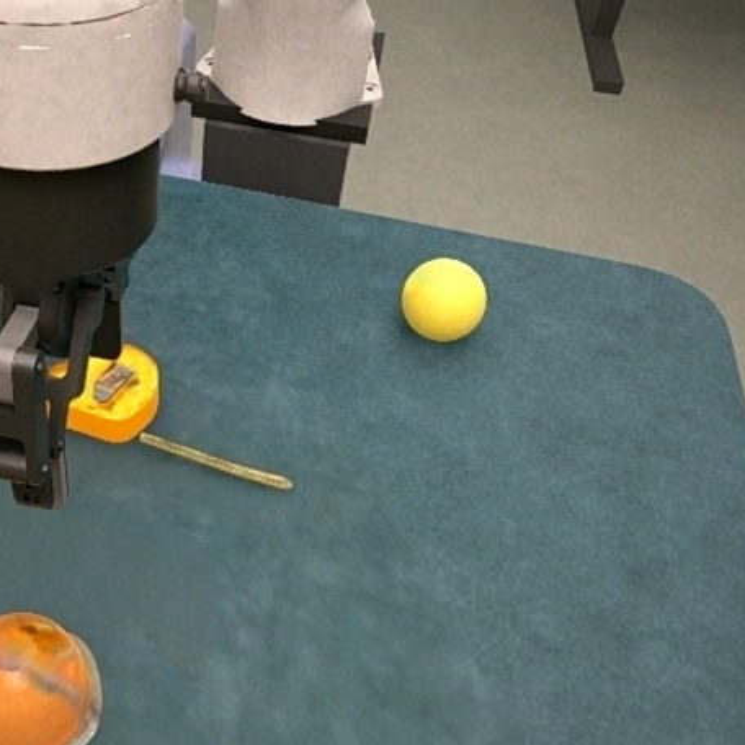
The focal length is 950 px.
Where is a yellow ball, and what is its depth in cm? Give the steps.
Position in the image: (450, 294)
Opposite edges: (401, 299), (485, 299)
Size in pixels = 485 − 401 = 84 px
Actual size ≈ 5.9 cm
Depth = focal length × actual size / size in pixels = 950 × 5.9 / 84 = 66.7 cm
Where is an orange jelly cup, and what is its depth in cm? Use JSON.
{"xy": [5, 690], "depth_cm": 44.4}
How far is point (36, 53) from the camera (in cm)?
25.7
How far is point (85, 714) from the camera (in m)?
0.483
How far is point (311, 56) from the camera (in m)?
0.855
